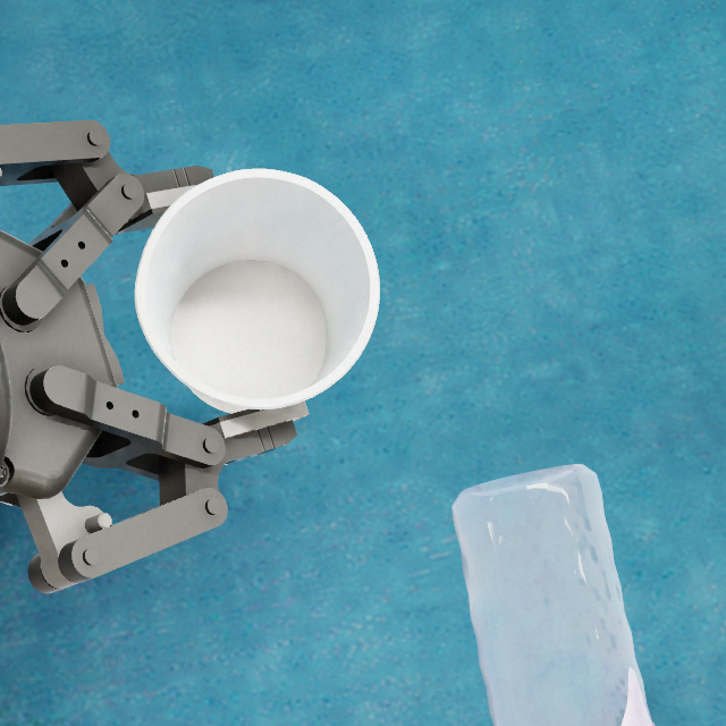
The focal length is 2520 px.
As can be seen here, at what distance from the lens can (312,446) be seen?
0.96 metres

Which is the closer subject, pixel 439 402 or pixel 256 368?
pixel 256 368

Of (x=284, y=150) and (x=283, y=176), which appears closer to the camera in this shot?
(x=283, y=176)

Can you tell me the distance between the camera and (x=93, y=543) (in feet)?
2.38

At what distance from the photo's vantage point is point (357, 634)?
3.104 feet

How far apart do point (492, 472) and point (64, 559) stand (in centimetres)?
27.2

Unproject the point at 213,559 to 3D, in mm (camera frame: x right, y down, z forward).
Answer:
(-56, 74, 948)

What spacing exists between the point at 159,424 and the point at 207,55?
0.27 metres

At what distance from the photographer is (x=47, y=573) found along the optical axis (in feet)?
2.39

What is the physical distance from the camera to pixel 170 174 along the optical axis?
0.78 metres

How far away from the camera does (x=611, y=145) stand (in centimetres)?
97.9

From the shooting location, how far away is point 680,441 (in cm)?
96.2

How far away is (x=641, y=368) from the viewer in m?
0.97

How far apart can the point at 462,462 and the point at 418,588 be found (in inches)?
2.00

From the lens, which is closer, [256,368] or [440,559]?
[256,368]

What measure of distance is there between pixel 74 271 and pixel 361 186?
0.25 meters

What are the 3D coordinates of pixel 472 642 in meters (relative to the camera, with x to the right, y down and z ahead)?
(0.041, 0.105, 0.947)
